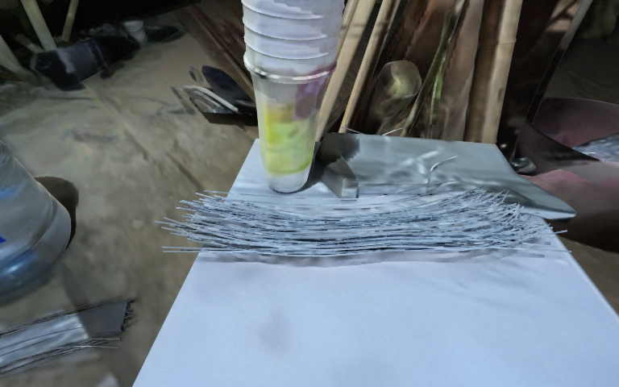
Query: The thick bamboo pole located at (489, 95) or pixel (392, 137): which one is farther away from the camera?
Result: the thick bamboo pole located at (489, 95)
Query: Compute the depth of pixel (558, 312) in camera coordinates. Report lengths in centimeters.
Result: roughly 24 centimeters
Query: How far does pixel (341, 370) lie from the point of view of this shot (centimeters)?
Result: roughly 20 centimeters
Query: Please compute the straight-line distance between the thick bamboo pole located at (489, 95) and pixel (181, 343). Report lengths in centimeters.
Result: roughly 73 centimeters
